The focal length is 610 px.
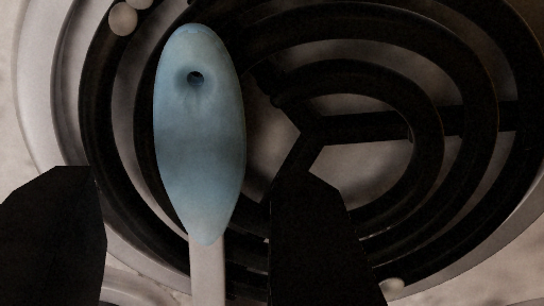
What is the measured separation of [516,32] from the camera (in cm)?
11.5

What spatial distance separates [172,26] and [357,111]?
0.048 m

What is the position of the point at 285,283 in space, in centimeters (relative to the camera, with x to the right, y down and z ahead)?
(0.2, 1.9, 8.8)

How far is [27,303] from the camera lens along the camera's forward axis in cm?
8.5

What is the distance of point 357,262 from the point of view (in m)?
0.091

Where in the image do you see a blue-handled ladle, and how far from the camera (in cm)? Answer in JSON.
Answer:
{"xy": [199, 130], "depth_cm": 12.0}

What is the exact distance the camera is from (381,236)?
15.4 centimetres

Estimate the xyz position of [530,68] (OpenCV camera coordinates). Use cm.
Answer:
(5.1, -1.7, 12.0)

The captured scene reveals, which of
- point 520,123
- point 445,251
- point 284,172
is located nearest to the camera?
point 284,172

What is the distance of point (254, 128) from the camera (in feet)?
0.472

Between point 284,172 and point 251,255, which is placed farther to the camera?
point 251,255

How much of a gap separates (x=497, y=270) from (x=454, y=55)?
91mm

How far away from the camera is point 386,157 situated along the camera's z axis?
0.149 meters

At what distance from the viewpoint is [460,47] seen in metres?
0.118

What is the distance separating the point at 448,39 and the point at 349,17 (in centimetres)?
2.0

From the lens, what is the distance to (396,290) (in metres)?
0.159

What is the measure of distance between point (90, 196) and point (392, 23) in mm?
64

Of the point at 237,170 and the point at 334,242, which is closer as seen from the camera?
the point at 334,242
